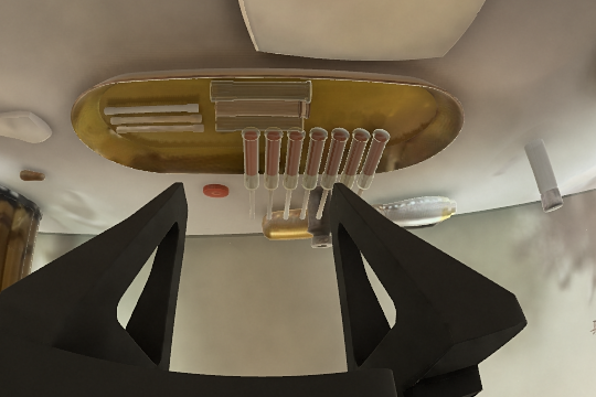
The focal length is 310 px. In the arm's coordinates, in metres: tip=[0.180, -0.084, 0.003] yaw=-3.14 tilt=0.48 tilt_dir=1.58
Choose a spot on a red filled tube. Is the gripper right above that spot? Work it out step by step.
Red filled tube: at (251, 183)
Going straight down, the gripper lands at: (258, 100)
Offset right in the picture: about -0.005 m
Offset up in the picture: about -0.066 m
Picture right, in the arm's axes = (cos(yaw), sin(yaw)) = (cos(-3.14), sin(-3.14)) = (-1.000, -0.002)
Picture up, in the arm's axes = (-sin(yaw), cos(yaw)) = (0.002, -1.000)
Move = offset right * picture right + offset up * picture up = -0.005 * (-1.000, -0.002) + (-0.066) * (0.002, -1.000) = (0.005, 0.066) m
Goal = tip + move = (0.180, -0.084) + (0.005, 0.066) = (0.185, -0.018) m
Distance to move = sqrt(0.005^2 + 0.066^2) = 0.066 m
Lined up (within 0.02 m)? 0.066 >= 0.02, so no
